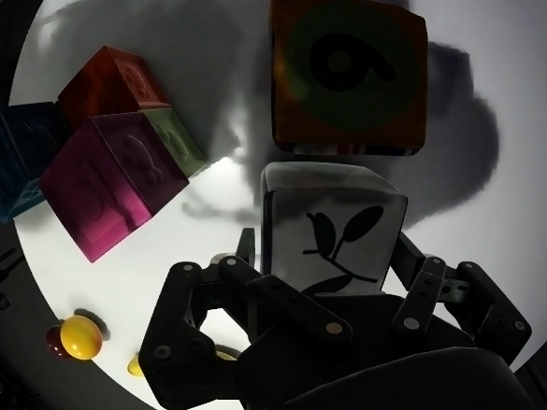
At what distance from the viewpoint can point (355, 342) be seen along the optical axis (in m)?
0.073

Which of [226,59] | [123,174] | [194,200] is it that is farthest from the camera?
[194,200]

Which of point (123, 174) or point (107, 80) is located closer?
point (123, 174)

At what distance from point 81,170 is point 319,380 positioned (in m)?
0.126

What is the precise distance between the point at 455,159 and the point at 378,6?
0.160 metres

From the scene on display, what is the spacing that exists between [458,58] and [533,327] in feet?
1.591

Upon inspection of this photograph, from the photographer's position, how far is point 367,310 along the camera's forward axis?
3.44 inches

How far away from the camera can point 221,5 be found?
0.533ft

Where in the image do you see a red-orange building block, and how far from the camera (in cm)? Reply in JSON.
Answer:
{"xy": [127, 73], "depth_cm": 14.7}

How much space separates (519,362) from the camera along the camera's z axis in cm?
32.6

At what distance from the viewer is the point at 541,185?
7.86 inches

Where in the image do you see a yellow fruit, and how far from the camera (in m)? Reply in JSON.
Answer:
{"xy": [78, 345], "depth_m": 0.234}

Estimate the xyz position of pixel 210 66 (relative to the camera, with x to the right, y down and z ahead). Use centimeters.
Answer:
(-4.7, -10.4, 18.0)

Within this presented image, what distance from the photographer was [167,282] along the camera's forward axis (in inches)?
3.80

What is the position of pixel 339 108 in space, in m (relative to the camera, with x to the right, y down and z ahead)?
(0.029, -0.043, 0.112)

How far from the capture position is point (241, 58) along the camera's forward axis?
0.178 m

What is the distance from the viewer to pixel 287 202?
0.441 ft

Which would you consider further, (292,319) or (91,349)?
(91,349)

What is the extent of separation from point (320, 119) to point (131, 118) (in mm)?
99
